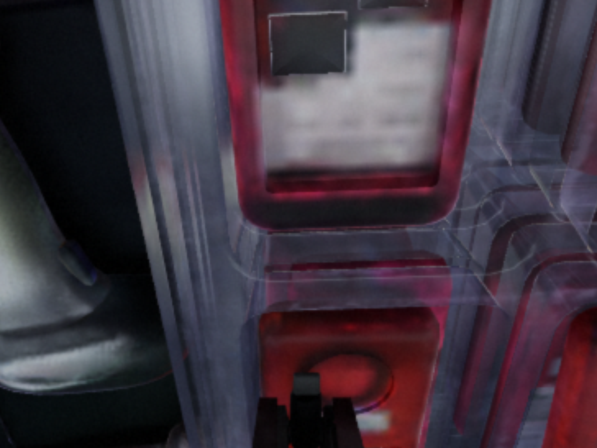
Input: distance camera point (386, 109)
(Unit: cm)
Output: 11 centimeters
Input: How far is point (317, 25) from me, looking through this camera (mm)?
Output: 95 millimeters
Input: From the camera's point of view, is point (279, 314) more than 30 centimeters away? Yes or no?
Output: no
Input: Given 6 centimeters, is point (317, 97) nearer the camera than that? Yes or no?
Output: no
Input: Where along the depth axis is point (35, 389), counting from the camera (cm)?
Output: 19 centimeters
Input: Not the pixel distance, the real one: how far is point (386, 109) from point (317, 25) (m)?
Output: 0.02 meters
